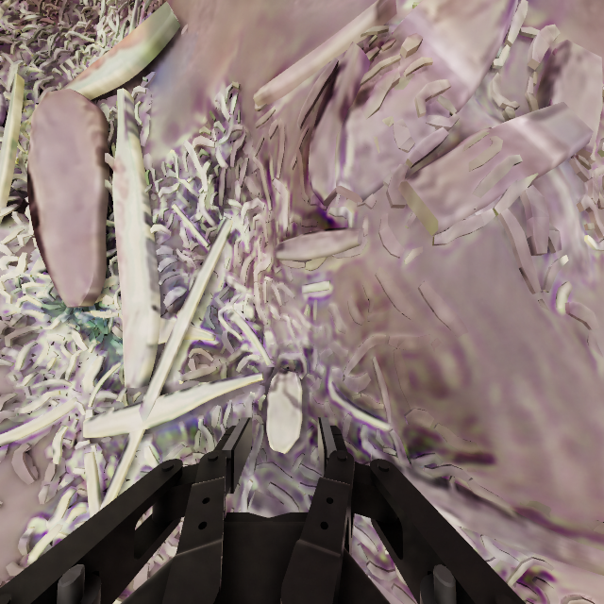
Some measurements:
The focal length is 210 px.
Does the pale wood offcut at x=136, y=219 fall at a range of less than 400 millimeters from the camera? Yes or no?
yes
Given the spot at pixel x=467, y=90 and the curved wood offcut at x=164, y=17, return the one closer to the camera.
the spot at pixel x=467, y=90
Straight-line distance, the spot at pixel x=131, y=244 to the pale wood offcut at x=136, y=219?
23 millimeters
Which is nearer to us in this shot, the pale wood chunk at x=282, y=429 or the spot at pixel x=382, y=82?
the spot at pixel x=382, y=82
How far off is the spot at pixel x=382, y=82 from the curved wood offcut at x=164, y=17?
216 millimeters
What's the range from the camera to the spot at pixel x=175, y=193?
189 millimeters
Identify the one closer to the camera: the spot at pixel x=374, y=131 or the spot at pixel x=57, y=402.
the spot at pixel x=374, y=131
